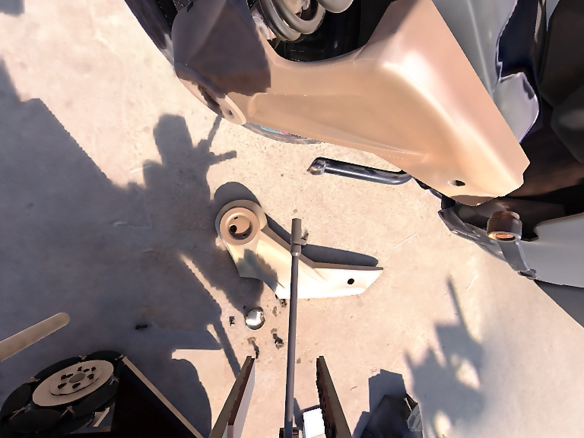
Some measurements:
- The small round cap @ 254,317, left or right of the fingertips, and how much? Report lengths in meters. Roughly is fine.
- Roughly 0.09 meters left.
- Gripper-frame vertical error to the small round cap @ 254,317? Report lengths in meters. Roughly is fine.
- Go 0.08 meters down.
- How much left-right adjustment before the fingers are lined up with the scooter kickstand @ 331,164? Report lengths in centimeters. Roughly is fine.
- I'd say 7 centimeters right.
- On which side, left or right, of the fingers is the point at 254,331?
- Left, judging by the image.
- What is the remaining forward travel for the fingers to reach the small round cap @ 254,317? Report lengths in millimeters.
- 322 millimeters forward.
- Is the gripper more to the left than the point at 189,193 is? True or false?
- false
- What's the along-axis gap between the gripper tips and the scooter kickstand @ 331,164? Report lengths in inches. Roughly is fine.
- 5 inches more.
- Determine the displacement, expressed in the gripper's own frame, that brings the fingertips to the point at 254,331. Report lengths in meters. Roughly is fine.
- It's 0.09 meters left, 0.11 meters down and 0.33 meters forward.
